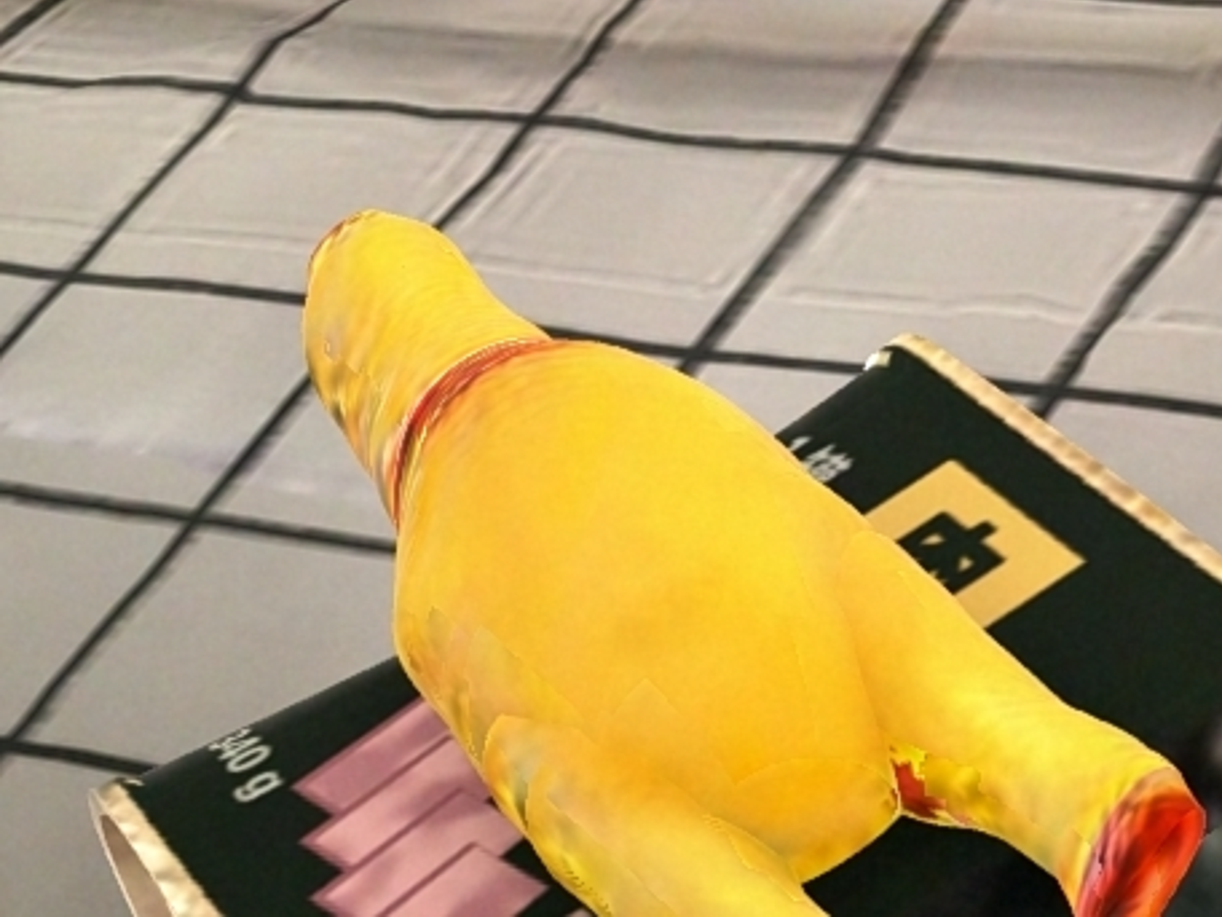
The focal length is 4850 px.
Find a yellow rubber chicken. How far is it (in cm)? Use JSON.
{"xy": [647, 660], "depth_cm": 39.6}
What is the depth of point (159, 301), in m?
0.598
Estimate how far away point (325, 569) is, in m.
0.547
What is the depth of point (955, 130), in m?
0.583
